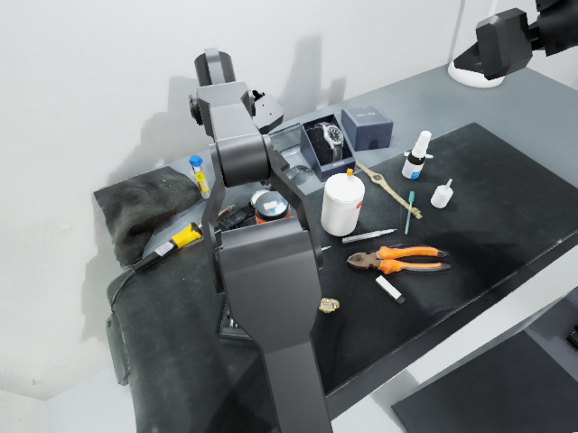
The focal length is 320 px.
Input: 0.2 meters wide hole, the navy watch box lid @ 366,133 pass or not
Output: Yep
